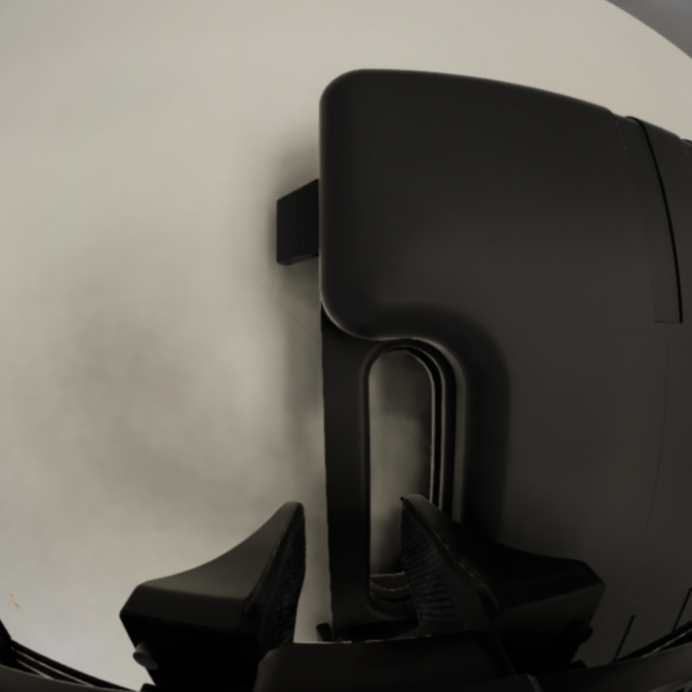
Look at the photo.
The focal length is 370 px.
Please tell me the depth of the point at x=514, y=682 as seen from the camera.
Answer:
17 millimeters
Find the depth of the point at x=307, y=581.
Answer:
145 millimeters
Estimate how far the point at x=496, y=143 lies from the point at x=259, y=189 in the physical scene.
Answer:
99 millimeters
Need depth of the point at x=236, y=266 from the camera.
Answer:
146 millimeters
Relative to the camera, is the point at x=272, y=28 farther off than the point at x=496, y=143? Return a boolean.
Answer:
True
